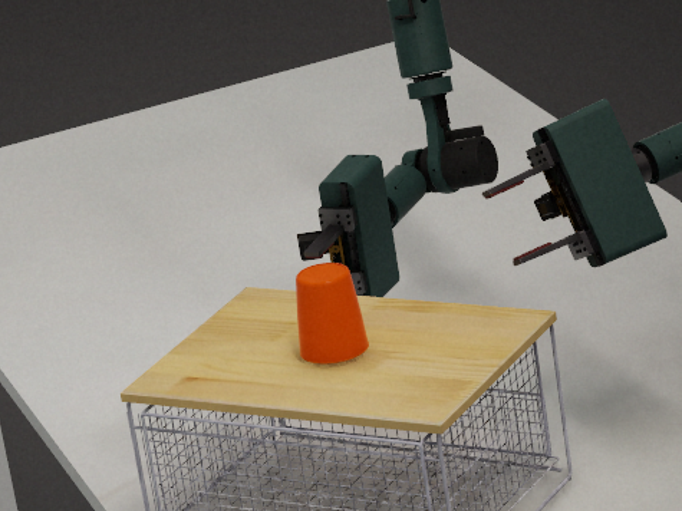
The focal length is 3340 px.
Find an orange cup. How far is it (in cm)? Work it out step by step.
Pixel: (339, 342)
Endpoints: (322, 262), (336, 362)
Size in pixels = sqrt((336 - 322)^2 + (362 - 262)^2) = 101 px
Physical size ≈ 10.2 cm
Distance = focal length * physical size / size in pixels = 3340 * 10.2 / 101 = 337.3 cm
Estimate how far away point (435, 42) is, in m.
3.729
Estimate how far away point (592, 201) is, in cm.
336.1
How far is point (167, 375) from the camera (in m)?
3.369
